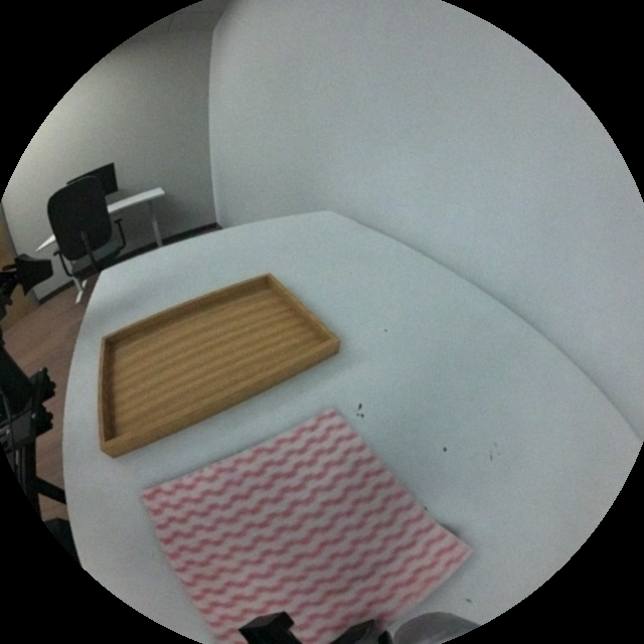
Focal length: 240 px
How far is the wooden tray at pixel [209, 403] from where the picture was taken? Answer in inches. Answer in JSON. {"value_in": 8.4}
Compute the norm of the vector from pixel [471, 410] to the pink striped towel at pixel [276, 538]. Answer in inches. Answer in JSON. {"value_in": 10.3}
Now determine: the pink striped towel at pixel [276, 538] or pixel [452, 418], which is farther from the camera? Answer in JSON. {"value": "pixel [452, 418]"}
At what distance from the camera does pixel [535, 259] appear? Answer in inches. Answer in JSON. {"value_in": 13.1}
